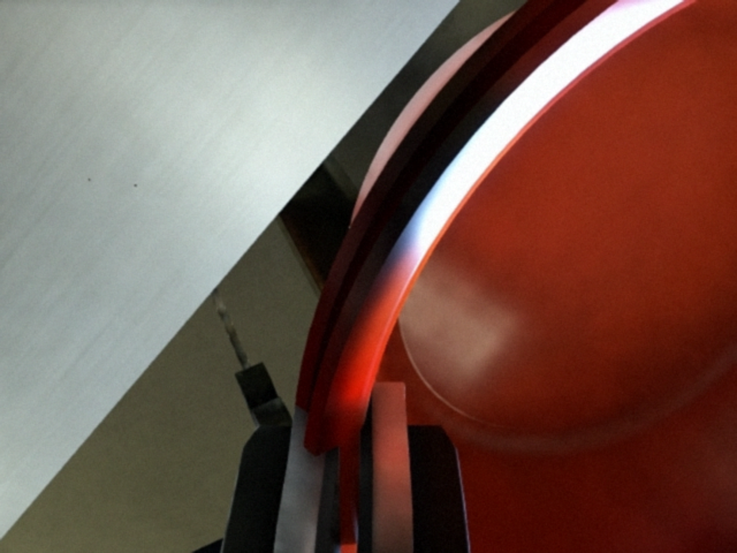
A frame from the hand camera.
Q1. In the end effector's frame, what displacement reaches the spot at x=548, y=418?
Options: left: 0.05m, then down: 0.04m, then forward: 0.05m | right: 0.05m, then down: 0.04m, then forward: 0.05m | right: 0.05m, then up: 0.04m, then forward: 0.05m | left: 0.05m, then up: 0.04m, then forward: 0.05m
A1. right: 0.05m, then down: 0.04m, then forward: 0.05m

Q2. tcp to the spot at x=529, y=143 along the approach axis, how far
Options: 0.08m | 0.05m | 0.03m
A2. 0.05m

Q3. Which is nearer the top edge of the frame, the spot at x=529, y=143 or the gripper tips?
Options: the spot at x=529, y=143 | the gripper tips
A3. the spot at x=529, y=143

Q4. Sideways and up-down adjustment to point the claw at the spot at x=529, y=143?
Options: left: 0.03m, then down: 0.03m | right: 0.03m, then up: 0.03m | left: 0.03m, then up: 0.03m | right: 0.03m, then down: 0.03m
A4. right: 0.03m, then up: 0.03m

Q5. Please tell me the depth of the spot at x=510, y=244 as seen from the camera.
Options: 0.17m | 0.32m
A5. 0.17m

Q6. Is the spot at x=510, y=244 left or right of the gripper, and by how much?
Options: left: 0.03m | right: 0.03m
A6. right: 0.03m

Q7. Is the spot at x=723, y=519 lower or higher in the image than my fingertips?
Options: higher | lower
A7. lower

